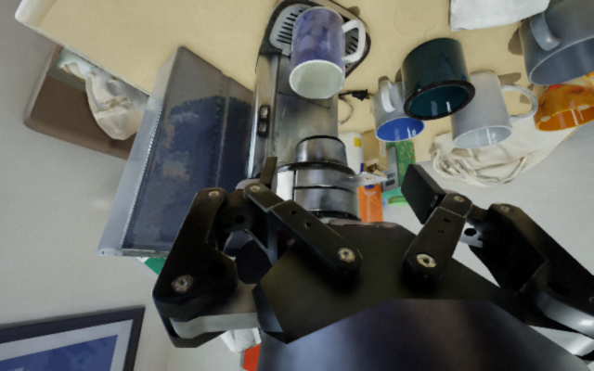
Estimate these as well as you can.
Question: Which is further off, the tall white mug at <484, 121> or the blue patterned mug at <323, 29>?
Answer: My answer is the tall white mug.

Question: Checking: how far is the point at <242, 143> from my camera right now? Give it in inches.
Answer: I'd estimate 18.5 inches.

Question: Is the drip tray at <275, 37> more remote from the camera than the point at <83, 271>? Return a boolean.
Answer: False

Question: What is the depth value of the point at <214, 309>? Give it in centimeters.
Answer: It's 7.2 centimeters away.

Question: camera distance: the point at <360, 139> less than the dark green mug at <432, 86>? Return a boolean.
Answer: False

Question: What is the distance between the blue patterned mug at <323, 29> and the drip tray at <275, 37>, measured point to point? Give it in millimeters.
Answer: roughly 98 millimeters

